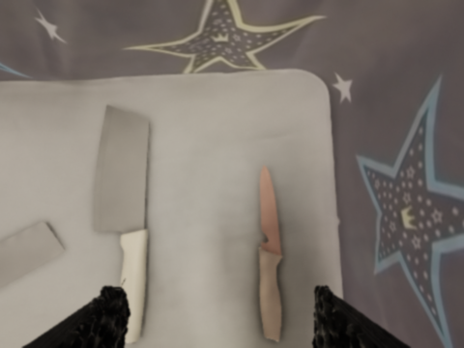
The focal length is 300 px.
How far sideways must you move the gripper to be aligned with the white handled cleaver knife at (120, 185) in m? Round it.
Answer:
left by 0.12 m
Is the gripper going to be short of the pink bladed paring knife at (269, 280) even after moving 0.31 m in the direction it points? Write 1 for yes and 0 for no.
Answer:
0
right of the claw: the pink bladed paring knife at (269, 280)? Write 1 for yes and 0 for no.
Answer:
1
What is the distance that the fingertips are from the grey bladed knife at (39, 243) in m? Round it.
Answer:
0.35 m
